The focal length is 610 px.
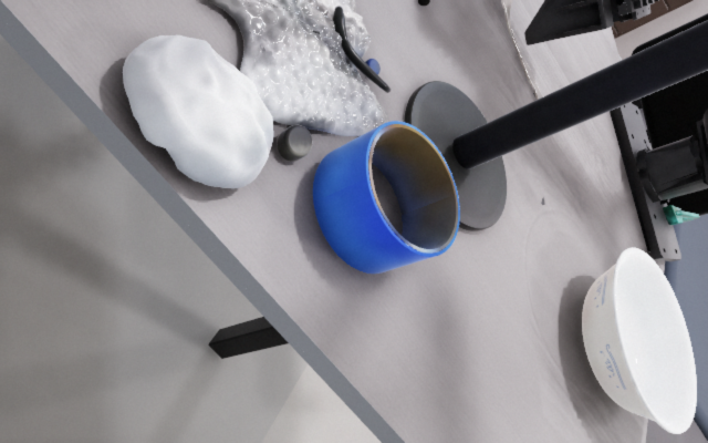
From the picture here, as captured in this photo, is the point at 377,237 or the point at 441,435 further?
the point at 441,435

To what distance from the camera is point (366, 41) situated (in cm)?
41.1

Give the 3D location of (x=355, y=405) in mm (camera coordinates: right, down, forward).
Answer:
(1, 102, 339)

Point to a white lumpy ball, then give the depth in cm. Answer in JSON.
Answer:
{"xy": [209, 130], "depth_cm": 27.3}

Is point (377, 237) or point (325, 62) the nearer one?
point (377, 237)

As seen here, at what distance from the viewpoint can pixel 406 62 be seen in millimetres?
452

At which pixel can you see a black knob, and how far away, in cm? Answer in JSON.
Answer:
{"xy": [295, 143], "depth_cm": 33.2}

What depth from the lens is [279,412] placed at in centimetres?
117.0

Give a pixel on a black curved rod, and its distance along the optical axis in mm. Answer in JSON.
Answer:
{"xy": [357, 63], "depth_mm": 385}

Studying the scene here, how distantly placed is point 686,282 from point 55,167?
5.869 feet

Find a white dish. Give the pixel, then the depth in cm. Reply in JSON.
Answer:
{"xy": [631, 341], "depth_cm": 57.8}

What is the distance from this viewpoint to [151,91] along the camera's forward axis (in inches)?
10.31

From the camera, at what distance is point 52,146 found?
100.6cm

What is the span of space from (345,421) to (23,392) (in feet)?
2.078

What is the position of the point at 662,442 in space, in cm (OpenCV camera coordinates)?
(76.2, 54.6, 150.6)

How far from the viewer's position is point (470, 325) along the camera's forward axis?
0.416 m

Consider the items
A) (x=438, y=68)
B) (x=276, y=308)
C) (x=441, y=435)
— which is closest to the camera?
(x=276, y=308)

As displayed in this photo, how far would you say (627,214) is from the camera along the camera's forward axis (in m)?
0.684

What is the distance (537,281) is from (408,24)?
0.751 feet

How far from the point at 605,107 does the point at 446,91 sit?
4.96 inches

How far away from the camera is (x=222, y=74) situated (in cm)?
28.0
